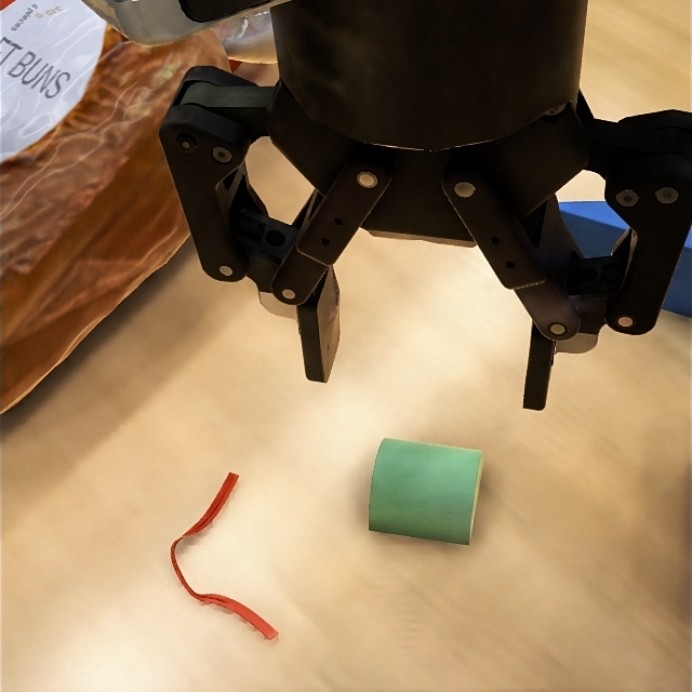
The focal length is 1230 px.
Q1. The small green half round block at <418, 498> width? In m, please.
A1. 0.037

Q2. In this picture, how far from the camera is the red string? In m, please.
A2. 0.415

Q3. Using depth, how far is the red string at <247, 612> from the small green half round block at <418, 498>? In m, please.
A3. 0.070

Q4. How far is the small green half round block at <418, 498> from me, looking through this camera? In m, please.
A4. 0.426

